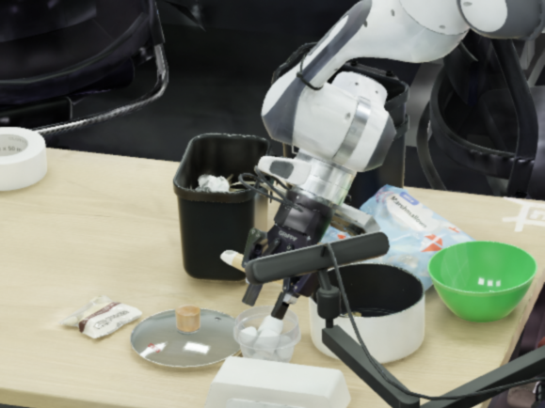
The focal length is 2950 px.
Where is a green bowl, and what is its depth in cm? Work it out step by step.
Location: (489, 290)
Opposite edges: (432, 281), (532, 281)
Apparent span = 532 - 432 = 100 px
Real span ≈ 14.3 cm
Distance from the camera = focal length × real span / apparent span = 2950 × 14.3 / 100 = 421.9 cm
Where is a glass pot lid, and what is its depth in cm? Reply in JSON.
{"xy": [166, 347], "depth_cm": 421.9}
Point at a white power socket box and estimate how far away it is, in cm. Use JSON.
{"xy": [260, 380], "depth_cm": 405.4}
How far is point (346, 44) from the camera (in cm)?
389.9
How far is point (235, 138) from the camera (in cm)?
447.6
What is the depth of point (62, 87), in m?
5.757
